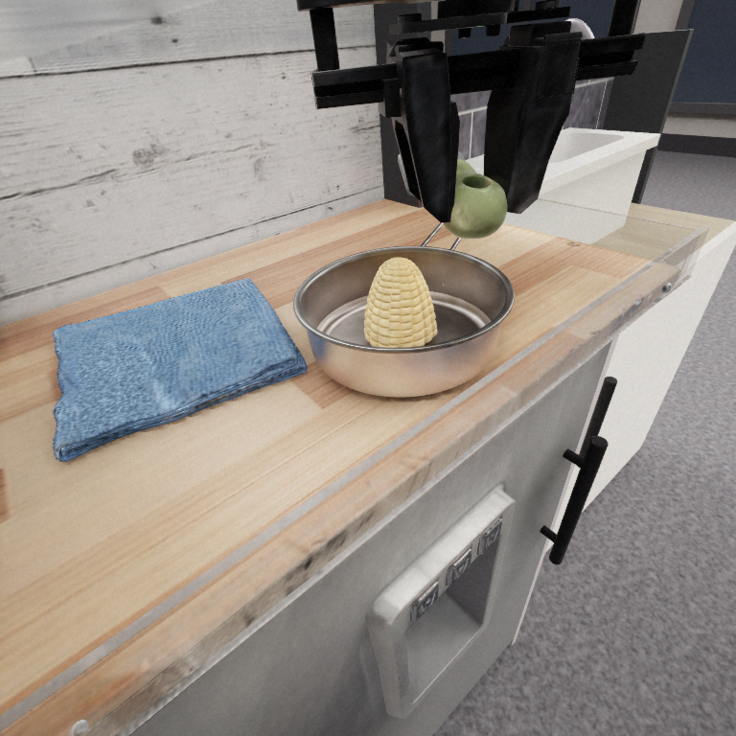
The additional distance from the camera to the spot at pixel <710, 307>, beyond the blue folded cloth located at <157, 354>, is 42.3 in.
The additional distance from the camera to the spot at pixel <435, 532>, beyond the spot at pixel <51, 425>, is 2.2 in.
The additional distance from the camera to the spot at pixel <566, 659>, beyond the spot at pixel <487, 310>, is 15.4 in.
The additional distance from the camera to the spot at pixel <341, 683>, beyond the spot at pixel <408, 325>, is 2.3 in.
